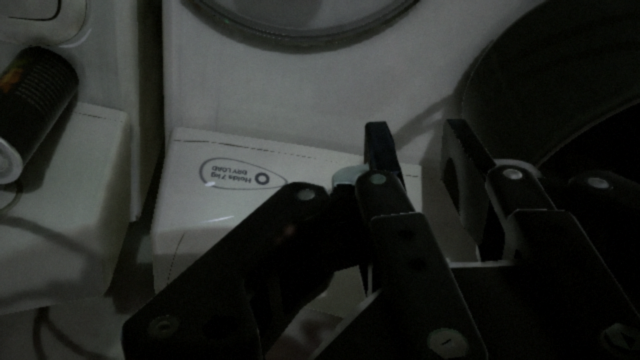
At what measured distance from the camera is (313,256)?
0.12 meters

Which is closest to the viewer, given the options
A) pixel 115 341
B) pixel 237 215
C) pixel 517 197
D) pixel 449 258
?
pixel 517 197

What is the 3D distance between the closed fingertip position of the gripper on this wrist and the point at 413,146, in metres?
0.24

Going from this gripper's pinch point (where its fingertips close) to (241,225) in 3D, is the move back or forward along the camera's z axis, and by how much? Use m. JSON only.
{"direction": "back", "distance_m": 0.060}

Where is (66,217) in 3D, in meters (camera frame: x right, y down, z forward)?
(-0.174, 0.026, 0.341)

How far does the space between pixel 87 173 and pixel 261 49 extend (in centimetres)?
15.1

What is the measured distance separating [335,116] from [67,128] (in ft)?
0.64

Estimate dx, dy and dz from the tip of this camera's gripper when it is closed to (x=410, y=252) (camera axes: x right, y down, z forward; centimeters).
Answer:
(-1.6, 2.4, -7.8)

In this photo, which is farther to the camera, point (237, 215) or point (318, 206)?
point (237, 215)

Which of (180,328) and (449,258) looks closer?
(180,328)

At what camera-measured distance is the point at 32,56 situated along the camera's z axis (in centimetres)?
31.9

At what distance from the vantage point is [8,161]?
0.28m

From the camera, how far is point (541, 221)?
0.323 feet

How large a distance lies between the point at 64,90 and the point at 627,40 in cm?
33.0

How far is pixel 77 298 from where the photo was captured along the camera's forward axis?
1.304 ft

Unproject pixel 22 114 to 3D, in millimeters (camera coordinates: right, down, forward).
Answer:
(-173, -38, 289)

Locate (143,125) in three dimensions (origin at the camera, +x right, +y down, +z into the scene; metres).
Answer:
(-0.148, -0.046, 0.416)

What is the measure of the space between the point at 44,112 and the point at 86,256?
0.381 feet

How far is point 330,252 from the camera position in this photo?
0.12 metres

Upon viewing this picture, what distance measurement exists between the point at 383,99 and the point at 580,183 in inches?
10.09

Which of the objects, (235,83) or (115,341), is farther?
(115,341)

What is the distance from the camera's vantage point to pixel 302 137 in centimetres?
39.6

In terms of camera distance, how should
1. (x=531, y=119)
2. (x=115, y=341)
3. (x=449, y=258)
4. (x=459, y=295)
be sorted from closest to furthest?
(x=459, y=295) → (x=531, y=119) → (x=449, y=258) → (x=115, y=341)

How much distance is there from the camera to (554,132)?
244 millimetres

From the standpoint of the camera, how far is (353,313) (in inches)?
3.72

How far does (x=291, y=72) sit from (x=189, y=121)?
0.300ft

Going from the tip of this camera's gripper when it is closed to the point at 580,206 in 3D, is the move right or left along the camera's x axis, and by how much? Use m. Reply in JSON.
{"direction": "right", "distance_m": 0.029}
